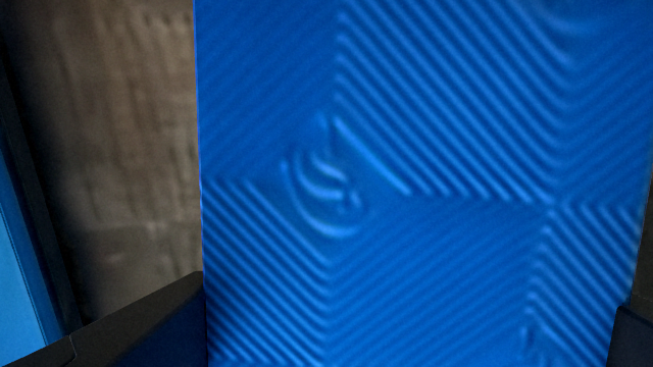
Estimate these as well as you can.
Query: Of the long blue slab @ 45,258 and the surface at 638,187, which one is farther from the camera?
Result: the long blue slab @ 45,258
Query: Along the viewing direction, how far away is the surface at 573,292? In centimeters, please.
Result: 9.2 centimeters
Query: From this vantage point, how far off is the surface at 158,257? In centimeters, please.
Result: 15.7 centimeters
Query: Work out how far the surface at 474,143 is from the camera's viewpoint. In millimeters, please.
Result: 85 millimeters
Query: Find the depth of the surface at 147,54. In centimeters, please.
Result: 14.0 centimeters
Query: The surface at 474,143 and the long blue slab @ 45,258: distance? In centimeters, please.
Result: 11.9 centimeters
